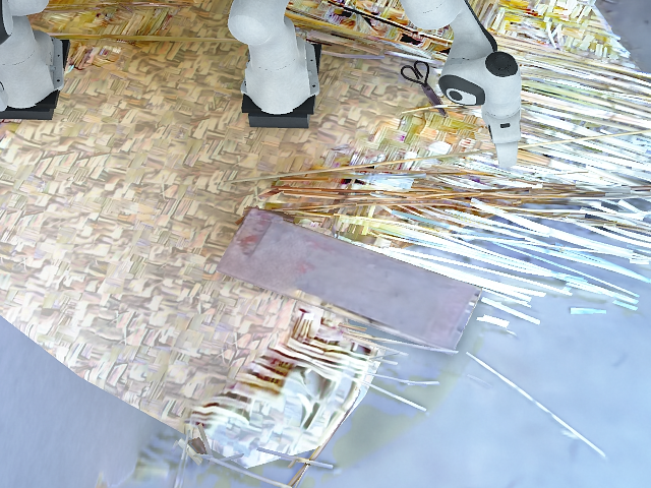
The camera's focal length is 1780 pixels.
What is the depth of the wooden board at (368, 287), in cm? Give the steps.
Actual size ≈ 56.7 cm
Endpoints: (231, 239), (467, 322)
Size in the image = √((467 - 231)² + (322 - 239)²) = 250 px
Distance = focal length · actual size / size in the image = 1780 · 56.7 / 250 = 403.7 cm
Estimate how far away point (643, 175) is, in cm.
400.5
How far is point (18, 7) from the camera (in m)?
3.96
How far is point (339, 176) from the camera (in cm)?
409.6
